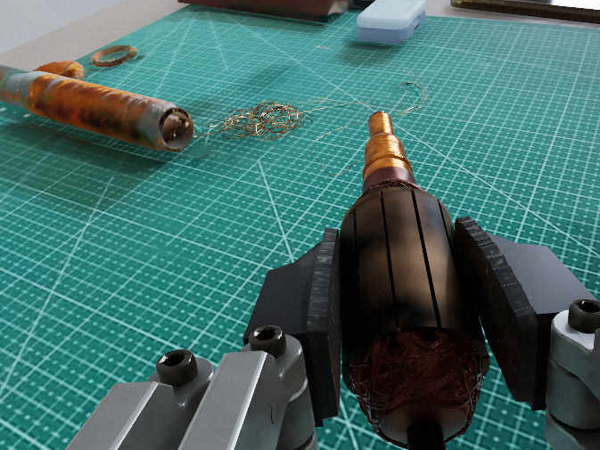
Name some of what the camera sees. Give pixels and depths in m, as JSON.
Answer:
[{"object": "pale blue earbud case", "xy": [372, 24], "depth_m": 0.385}, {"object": "rotor", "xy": [430, 363], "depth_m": 0.091}, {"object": "copper-wound tube", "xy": [41, 93], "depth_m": 0.338}]

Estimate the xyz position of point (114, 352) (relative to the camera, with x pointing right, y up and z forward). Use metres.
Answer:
(-0.071, -0.050, 0.198)

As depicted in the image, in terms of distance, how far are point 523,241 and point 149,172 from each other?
0.684ft

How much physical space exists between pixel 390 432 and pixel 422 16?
1.269 feet

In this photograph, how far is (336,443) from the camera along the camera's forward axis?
0.504 feet

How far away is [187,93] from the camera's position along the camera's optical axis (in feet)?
1.212

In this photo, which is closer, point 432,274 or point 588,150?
point 432,274

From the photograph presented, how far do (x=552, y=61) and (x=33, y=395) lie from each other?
0.358 metres

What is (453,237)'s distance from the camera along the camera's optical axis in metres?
0.120

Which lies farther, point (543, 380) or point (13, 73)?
point (13, 73)

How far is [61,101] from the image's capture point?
1.074 ft

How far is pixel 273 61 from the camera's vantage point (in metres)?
0.393

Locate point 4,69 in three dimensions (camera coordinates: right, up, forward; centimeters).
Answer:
(-20.5, 10.9, 37.2)

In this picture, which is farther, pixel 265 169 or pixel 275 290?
pixel 265 169

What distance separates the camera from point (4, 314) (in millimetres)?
224

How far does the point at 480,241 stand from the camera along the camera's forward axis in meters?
0.101

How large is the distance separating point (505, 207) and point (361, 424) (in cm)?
12.8

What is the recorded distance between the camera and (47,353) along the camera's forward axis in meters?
0.203
